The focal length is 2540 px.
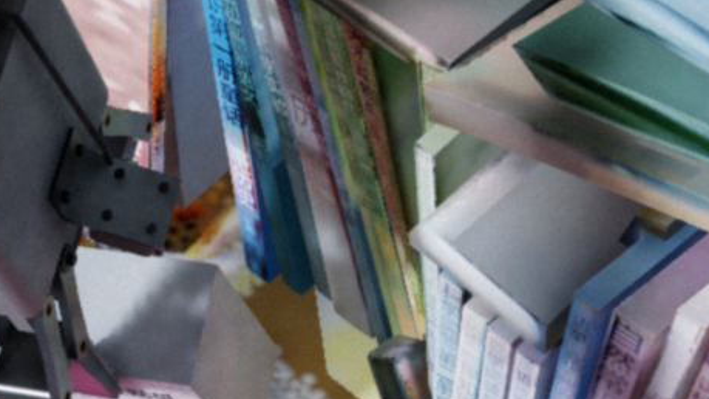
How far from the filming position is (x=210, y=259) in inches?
44.27

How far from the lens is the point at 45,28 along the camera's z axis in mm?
840

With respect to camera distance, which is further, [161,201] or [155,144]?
[155,144]

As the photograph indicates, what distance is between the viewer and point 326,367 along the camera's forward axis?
1088 millimetres

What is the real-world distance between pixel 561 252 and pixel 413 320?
16.5 cm

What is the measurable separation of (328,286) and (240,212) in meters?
0.050

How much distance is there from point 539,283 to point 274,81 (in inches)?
7.18

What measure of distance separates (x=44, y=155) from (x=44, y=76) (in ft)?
0.092

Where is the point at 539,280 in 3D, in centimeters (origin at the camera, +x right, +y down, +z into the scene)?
(6.5, 2.8, 89.2)

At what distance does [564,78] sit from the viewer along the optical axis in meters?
0.873

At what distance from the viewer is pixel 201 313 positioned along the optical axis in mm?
985

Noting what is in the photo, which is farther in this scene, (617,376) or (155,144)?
(155,144)

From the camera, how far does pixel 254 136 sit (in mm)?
1052

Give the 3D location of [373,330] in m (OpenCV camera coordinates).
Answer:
(0.008, 0.056, 1.091)

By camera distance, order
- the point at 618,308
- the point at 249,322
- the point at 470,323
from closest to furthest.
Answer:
the point at 618,308, the point at 470,323, the point at 249,322

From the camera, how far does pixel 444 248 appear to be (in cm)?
90.7

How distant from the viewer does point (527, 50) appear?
878mm
